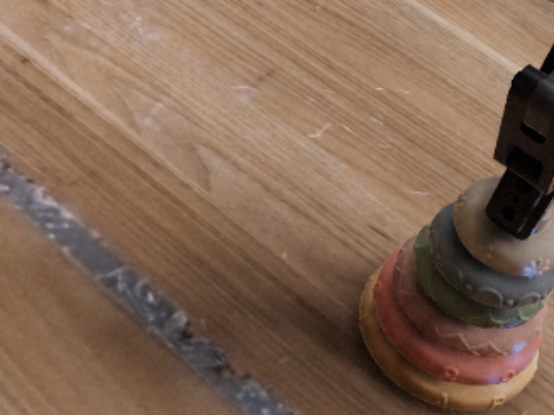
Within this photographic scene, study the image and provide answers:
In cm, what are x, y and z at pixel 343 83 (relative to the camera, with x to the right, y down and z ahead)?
(4.4, -8.3, 58.8)

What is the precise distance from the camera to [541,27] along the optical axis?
0.694 meters

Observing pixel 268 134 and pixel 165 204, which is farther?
pixel 268 134

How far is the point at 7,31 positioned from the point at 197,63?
121mm

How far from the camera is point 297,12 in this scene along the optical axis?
63.6cm

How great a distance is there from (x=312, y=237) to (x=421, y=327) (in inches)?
3.85

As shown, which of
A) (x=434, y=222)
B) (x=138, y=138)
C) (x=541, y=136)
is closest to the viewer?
(x=541, y=136)

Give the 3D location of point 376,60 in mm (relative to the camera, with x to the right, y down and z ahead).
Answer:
(70, -103, 616)

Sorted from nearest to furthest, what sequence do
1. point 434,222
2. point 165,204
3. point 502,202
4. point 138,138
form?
point 502,202 → point 434,222 → point 165,204 → point 138,138

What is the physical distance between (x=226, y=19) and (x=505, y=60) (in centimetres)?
21.0

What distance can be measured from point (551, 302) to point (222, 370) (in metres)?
0.195

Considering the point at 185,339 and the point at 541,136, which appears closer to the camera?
the point at 541,136

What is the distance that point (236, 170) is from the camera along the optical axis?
508 mm

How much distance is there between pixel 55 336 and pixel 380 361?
0.155 metres

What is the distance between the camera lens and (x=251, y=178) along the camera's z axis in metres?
0.506

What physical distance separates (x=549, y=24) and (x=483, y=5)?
0.180 feet

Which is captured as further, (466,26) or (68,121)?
(466,26)

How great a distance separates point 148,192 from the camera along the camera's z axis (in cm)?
48.1

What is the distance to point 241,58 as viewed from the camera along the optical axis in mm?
584

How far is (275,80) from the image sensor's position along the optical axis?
57.5 cm

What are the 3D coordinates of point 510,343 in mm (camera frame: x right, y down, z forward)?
(107, 62, 402)

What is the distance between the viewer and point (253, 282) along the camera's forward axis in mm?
452

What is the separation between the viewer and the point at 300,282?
0.459 metres
